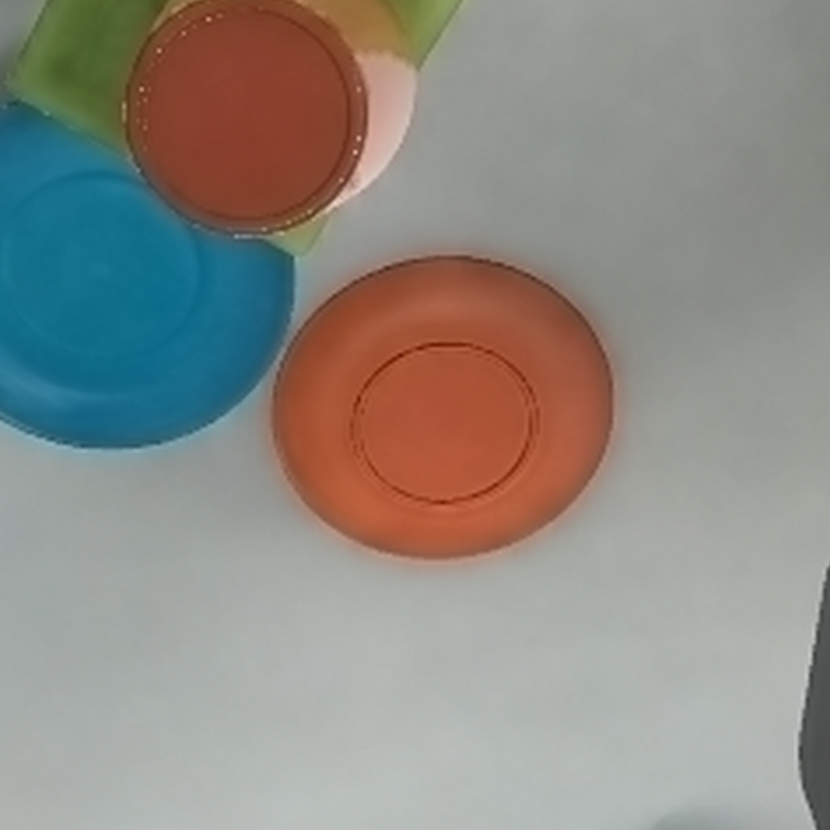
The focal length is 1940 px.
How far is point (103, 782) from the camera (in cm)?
61.2
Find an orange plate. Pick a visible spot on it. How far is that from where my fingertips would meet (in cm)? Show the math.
Where the fingertips would meet: pixel (315, 577), depth ≈ 16.1 cm
Orange plate: pixel (492, 453), depth ≈ 55.2 cm
Ahead = object depth − fingertip depth = 55.2 − 16.1 = 39.1 cm
Right of the fingertips ≈ 5.7 cm
Down from the fingertips ≈ 0.8 cm
Distance = √(ahead² + right² + down²) = √(39.1² + 5.7² + 0.8²) = 39.5 cm
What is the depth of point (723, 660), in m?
0.595
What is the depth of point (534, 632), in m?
0.589
